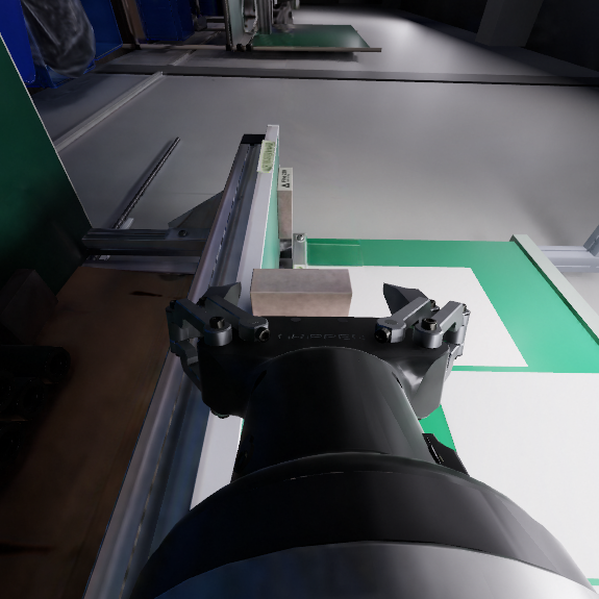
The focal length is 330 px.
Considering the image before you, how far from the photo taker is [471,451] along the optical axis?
37.9 centimetres

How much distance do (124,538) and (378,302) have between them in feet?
1.49

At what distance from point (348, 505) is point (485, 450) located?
424mm

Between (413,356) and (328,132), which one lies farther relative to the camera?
(328,132)

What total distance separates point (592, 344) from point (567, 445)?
19.1 centimetres

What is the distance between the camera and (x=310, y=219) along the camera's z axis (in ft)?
2.75

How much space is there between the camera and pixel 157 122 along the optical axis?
133.4cm

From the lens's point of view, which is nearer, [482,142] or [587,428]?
[587,428]

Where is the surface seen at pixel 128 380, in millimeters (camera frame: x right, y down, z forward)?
(-244, 114, 468)

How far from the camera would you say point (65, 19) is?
4.282 feet

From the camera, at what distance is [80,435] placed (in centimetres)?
41.0

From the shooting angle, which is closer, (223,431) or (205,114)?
(223,431)

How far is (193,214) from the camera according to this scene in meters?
0.63

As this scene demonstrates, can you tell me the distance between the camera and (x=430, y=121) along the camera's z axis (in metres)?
1.44

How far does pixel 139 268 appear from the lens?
2.111 feet

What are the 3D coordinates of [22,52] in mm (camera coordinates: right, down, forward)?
(-792, -707, 895)

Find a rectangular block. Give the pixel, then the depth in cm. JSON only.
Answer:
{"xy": [285, 228], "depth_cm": 55.9}

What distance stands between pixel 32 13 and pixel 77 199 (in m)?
1.23
